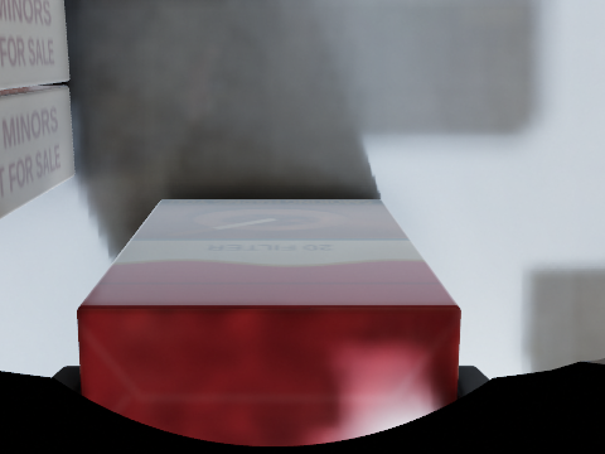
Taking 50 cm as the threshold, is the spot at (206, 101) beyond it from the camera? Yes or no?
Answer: No
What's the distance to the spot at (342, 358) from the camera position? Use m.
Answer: 0.117
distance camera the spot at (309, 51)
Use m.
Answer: 0.194
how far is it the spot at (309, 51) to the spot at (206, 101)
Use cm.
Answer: 2.8
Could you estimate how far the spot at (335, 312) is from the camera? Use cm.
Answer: 11.5
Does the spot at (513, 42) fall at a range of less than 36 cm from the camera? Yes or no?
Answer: Yes
